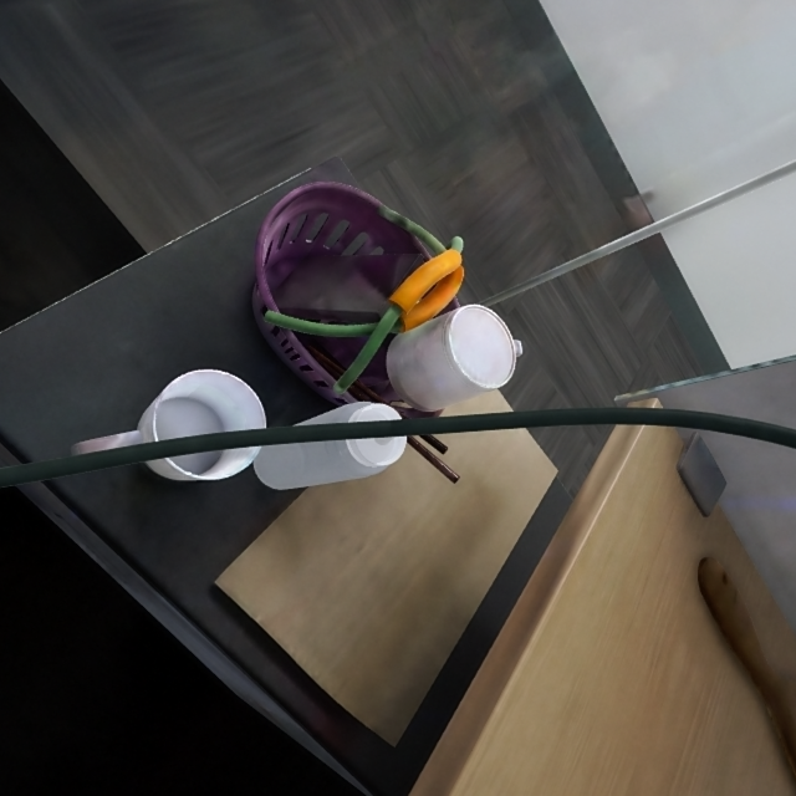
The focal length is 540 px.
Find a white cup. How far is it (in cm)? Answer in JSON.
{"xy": [475, 360], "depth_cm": 40.8}
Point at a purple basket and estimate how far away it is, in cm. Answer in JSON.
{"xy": [368, 220], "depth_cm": 47.3}
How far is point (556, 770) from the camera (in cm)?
30.9
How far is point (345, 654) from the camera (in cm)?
47.1
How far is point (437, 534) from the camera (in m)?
0.554
